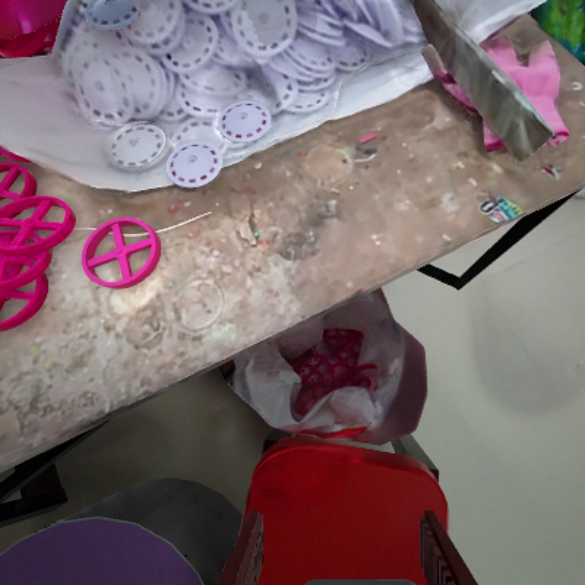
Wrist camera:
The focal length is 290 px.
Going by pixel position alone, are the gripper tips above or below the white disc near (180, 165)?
The gripper tips appear below the white disc near (180, 165) in the shot.

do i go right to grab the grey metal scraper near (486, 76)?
yes

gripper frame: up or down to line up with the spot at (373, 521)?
Shift down.

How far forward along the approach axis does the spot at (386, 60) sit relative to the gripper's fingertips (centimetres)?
About 17.2cm along the axis.

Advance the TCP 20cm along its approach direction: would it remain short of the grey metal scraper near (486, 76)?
no

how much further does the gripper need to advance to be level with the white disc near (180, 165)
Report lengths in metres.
Estimated 0.130m.

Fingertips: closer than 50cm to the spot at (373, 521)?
yes

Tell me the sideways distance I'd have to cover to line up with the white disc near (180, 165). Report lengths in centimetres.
Best guess: 14.2cm left.

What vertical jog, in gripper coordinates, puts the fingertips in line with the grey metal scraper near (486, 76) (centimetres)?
Move 30.4cm up.

